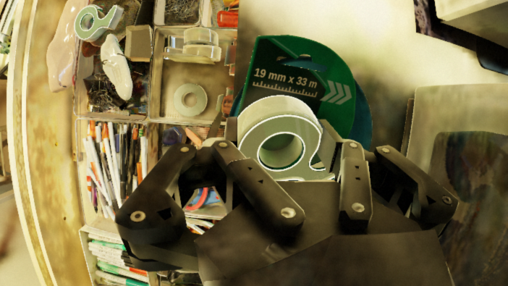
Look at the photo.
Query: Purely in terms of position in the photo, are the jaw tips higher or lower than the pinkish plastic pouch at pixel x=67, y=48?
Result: The jaw tips are lower in the photo.
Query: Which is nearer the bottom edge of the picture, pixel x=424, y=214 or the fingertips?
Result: Pixel x=424, y=214 is closer to the bottom edge than the fingertips.
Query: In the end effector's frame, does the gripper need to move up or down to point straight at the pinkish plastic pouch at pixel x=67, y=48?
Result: It's up in the gripper's frame.
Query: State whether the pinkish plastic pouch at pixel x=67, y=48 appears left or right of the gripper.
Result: Left, I think.
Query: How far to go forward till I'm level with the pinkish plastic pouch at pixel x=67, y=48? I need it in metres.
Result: 0.217 metres in the pointing direction.
